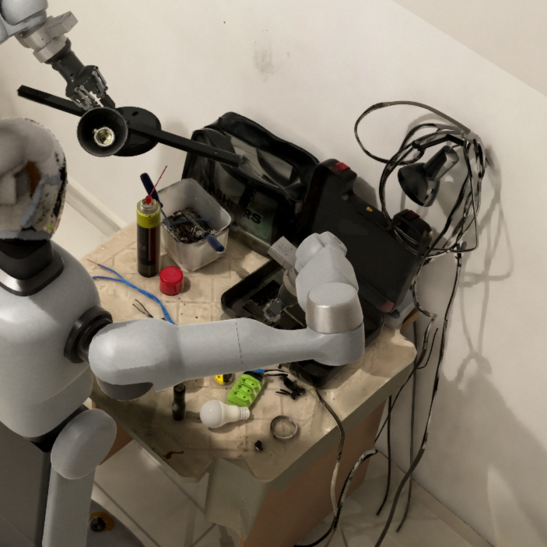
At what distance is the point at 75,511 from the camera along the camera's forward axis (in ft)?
7.749

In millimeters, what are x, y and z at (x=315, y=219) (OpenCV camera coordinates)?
(97, -125, 2687)

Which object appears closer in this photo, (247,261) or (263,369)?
(263,369)

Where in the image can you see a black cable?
[440, 236]

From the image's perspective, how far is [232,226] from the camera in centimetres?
273.3

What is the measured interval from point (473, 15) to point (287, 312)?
0.813 metres

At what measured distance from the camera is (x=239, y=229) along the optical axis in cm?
273.3

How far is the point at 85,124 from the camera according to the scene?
7.508 ft

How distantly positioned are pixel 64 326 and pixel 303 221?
0.944 metres

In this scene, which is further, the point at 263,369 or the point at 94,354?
the point at 263,369

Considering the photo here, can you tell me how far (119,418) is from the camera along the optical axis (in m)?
2.422

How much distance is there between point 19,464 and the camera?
2.256 metres

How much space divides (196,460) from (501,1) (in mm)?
1078

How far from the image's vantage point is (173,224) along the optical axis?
2.737 metres

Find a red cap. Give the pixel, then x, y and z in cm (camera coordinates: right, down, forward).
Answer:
(171, 275), at (-23.1, 0.5, 262.7)

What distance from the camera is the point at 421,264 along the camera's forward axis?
2.473 m

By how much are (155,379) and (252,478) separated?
2.000 ft

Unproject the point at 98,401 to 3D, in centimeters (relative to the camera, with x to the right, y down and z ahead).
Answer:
(-37.1, 27.1, 245.3)

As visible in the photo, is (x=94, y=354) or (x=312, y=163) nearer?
(x=94, y=354)
